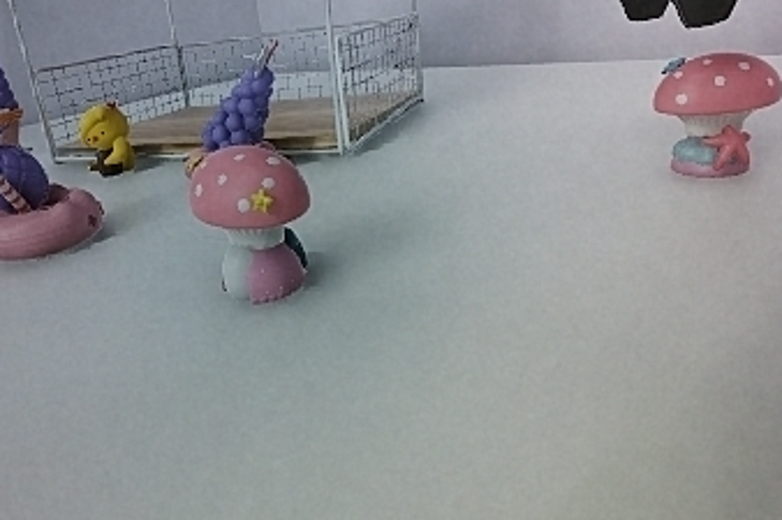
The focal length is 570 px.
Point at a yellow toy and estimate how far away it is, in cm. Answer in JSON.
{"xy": [116, 153], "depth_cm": 43.6}
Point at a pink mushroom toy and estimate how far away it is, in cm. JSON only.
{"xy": [239, 195], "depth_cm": 18.9}
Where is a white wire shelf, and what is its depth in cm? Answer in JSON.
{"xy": [341, 123], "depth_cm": 38.9}
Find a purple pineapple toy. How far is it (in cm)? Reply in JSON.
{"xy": [21, 202], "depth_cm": 28.6}
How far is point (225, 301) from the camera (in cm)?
21.7
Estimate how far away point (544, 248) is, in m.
0.222
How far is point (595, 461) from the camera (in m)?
0.122
